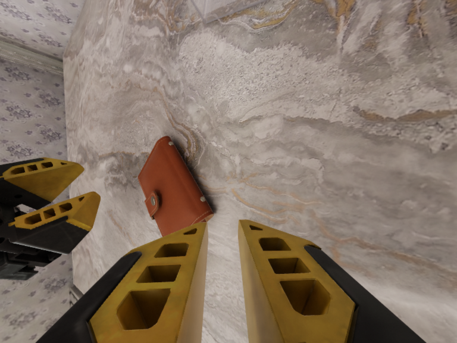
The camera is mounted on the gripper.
Vertical TCP aim correction toward the spot at pixel (x=324, y=120) (wrist cam): up
planar TCP move to the spot at pixel (x=251, y=156) (inches; use signs: + is right and down): [1, -1]
horizontal and vertical fingertip correction for the spot at pixel (x=182, y=51) (inches; positive means right and down): [-2, -4]
approach-axis distance from the jaw tips to the brown card holder @ (x=156, y=178) (inches): 4
